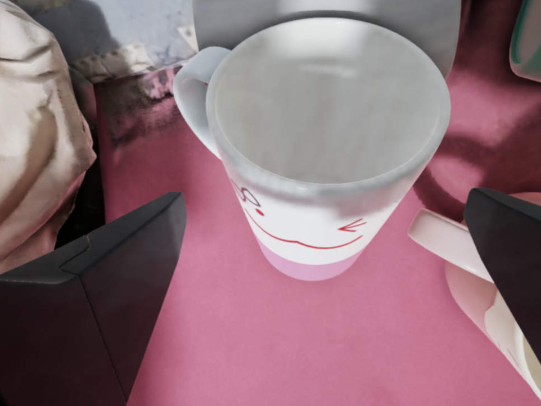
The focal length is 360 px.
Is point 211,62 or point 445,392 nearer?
point 211,62

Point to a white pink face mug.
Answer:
(294,155)

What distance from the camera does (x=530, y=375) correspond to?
135 millimetres

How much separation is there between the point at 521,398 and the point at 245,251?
19.3 cm

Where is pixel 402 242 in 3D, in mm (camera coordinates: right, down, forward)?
(81, 24, 225)

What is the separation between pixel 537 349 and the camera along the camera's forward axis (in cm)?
8.4

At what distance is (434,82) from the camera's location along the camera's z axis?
0.12 meters

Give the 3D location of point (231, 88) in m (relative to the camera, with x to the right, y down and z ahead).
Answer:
(-0.015, -0.044, 0.140)

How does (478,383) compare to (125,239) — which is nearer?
(125,239)

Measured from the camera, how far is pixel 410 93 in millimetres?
139

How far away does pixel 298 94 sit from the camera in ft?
0.55

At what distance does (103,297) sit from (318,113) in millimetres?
136

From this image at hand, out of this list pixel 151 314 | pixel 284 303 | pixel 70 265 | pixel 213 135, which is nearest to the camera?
pixel 70 265

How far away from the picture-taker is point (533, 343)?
0.09m

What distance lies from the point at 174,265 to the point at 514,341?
0.13 metres

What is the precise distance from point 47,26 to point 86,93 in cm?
4.5

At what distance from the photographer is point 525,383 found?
22.4 centimetres

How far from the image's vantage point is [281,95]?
0.17 metres
